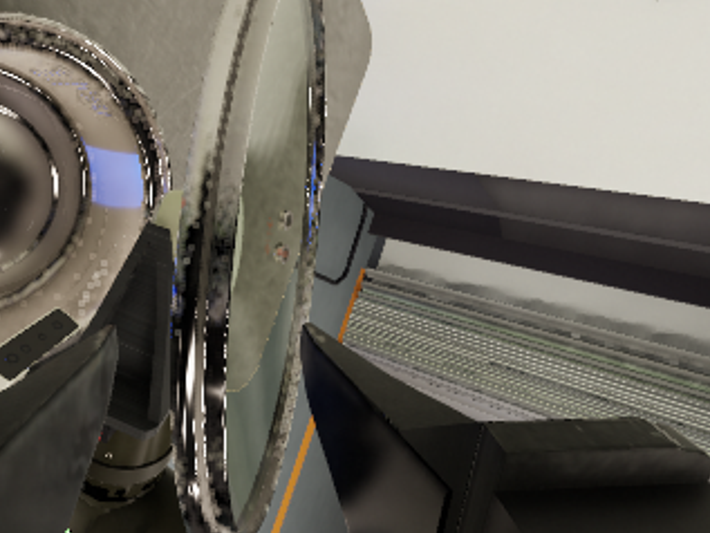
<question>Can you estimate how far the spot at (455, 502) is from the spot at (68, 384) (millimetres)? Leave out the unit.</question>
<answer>71</answer>
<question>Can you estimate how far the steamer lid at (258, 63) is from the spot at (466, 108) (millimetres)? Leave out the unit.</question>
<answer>1155</answer>
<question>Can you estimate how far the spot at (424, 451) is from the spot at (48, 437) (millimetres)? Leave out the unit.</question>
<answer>65</answer>
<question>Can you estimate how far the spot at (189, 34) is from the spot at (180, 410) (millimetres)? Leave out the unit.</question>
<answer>545</answer>
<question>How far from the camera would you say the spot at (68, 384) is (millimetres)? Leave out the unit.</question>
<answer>83</answer>
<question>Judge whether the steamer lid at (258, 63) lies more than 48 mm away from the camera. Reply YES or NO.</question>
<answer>YES</answer>
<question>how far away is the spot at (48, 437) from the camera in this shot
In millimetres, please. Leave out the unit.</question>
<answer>76</answer>
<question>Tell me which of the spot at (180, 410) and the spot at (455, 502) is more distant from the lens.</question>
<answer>spot at (180, 410)</answer>
